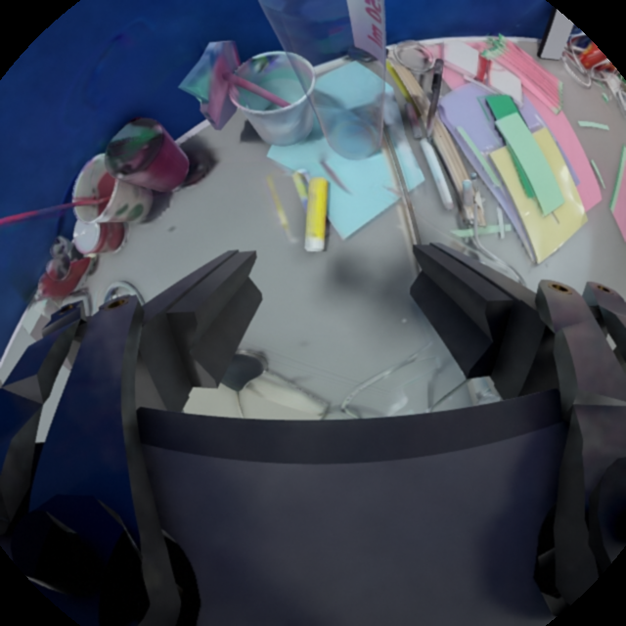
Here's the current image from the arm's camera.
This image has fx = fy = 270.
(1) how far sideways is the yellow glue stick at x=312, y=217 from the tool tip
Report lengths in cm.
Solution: 1.6 centimeters left.
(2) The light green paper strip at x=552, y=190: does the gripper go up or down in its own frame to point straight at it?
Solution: Up.
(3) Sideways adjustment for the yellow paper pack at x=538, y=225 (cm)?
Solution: 26.0 centimeters right.
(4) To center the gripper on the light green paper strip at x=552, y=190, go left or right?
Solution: Right.
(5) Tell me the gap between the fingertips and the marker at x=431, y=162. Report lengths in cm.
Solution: 21.8 centimeters.
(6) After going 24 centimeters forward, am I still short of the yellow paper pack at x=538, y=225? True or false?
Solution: False.
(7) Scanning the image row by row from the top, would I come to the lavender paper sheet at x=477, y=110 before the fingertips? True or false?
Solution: True.
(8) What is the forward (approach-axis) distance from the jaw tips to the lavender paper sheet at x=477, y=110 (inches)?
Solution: 8.1 inches.
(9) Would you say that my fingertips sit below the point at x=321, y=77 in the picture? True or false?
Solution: True.
